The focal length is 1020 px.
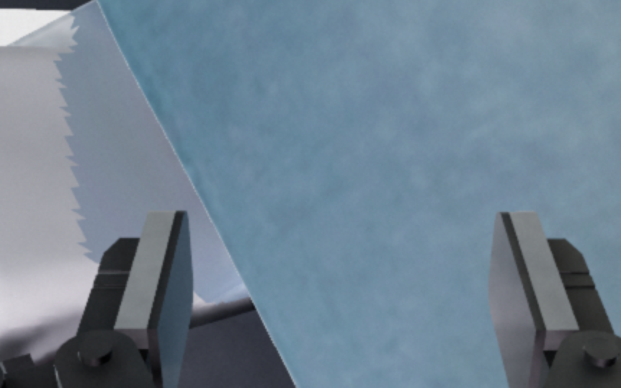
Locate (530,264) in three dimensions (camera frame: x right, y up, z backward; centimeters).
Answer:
(3.7, -1.2, -17.0)

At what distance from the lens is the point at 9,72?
2.265 feet

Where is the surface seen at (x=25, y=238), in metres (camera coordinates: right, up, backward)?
(-0.172, -0.027, -0.617)

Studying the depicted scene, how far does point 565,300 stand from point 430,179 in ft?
0.819

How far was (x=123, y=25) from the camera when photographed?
0.514 m

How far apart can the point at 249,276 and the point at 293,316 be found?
3.0 cm

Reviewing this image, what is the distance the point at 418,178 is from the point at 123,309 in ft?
0.868

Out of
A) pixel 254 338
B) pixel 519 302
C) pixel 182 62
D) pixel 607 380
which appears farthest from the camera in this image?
pixel 254 338

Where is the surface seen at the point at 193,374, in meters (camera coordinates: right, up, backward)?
(-0.075, -0.116, -0.659)

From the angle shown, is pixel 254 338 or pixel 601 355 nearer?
pixel 601 355

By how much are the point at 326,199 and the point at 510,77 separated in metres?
0.103

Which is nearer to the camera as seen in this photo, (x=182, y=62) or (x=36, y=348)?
(x=182, y=62)

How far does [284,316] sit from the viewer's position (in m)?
0.467

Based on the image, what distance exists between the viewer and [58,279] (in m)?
0.619

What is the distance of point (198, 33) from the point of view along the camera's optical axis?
0.482 metres

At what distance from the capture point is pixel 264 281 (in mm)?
472

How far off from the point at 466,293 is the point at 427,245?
0.082ft

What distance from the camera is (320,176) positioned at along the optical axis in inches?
17.51

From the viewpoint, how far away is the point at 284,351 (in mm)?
469

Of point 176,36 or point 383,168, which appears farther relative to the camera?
point 176,36

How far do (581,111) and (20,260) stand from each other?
0.366 metres

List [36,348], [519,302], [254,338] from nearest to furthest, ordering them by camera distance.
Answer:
[519,302], [36,348], [254,338]

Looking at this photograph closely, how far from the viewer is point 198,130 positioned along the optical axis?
0.489 m
